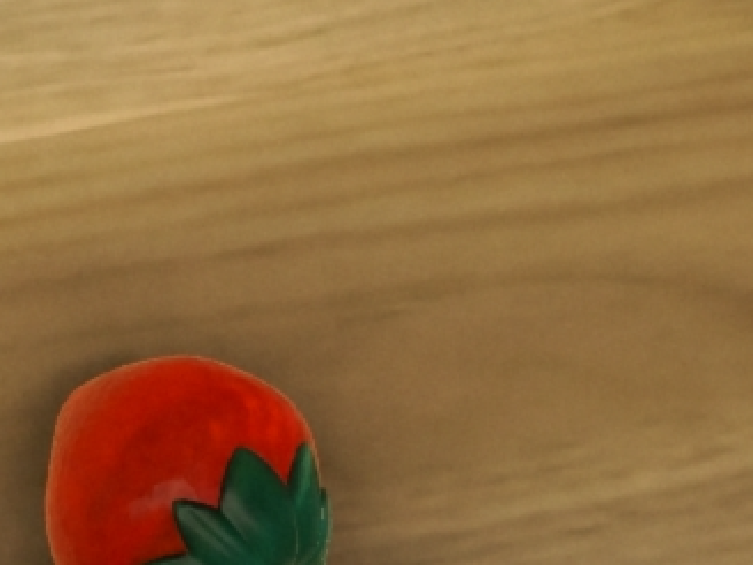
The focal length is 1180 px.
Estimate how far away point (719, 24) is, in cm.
24.4
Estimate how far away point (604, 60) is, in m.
0.240
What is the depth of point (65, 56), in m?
0.238
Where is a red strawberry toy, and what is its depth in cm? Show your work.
Location: (223, 465)
Opposite edges: (46, 507), (330, 507)
Size in the image = 330 - 46 = 284 px
True size ~ 4.2 cm
Depth = focal length * true size / size in the image = 1180 * 4.2 / 284 = 17.5 cm
